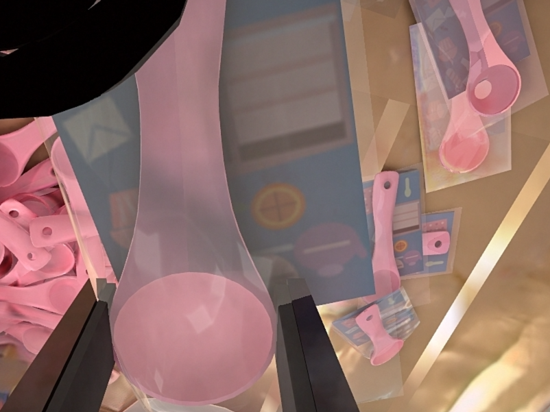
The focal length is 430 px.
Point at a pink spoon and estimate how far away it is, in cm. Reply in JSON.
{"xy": [36, 295], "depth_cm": 33.6}
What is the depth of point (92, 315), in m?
0.086
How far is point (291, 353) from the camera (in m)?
0.077
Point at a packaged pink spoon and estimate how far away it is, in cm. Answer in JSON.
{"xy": [466, 49], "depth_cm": 29.0}
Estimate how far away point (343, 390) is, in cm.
6.9
